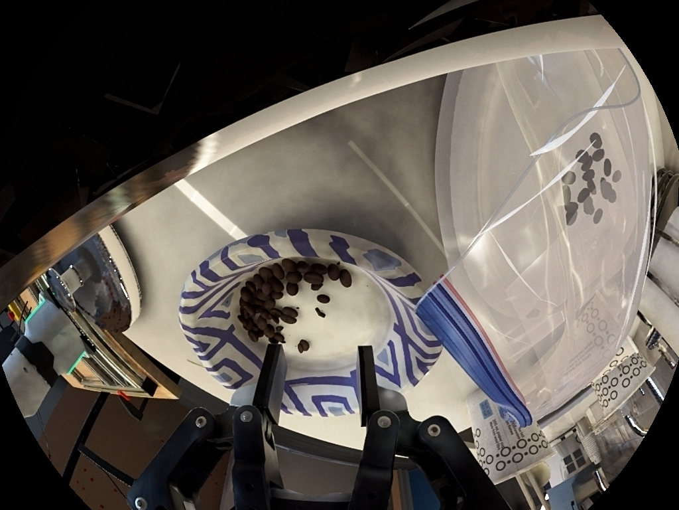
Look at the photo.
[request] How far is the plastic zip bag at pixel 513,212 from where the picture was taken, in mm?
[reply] It's roughly 50mm from the lens.
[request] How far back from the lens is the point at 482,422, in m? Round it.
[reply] Roughly 0.18m.
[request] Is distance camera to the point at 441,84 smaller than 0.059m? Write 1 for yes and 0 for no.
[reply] 0
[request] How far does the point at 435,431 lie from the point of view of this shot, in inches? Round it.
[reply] That's 3in.
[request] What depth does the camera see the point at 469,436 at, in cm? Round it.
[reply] Close to 43cm.
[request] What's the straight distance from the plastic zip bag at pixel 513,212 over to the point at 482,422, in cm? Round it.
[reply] Straight line: 25cm.
